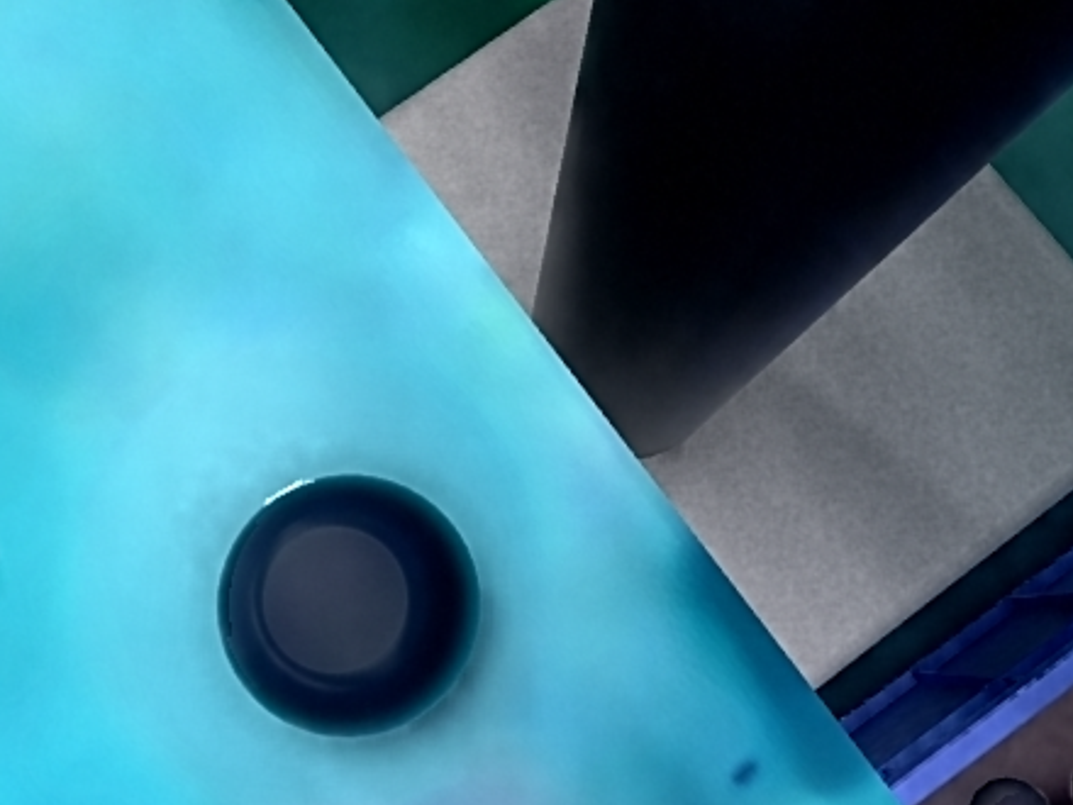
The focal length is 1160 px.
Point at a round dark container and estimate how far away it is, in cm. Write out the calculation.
Position in the image: (379, 572)
Edges: (348, 473), (348, 738)
Size in pixels = 738 − 473 = 265 px
Physical size ≈ 5.8 cm
Distance from the camera = focal length × physical size / size in pixels = 1160 × 5.8 / 265 = 25.4 cm
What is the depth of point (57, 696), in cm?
27.4
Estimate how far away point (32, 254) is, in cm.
29.4
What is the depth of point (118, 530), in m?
0.281
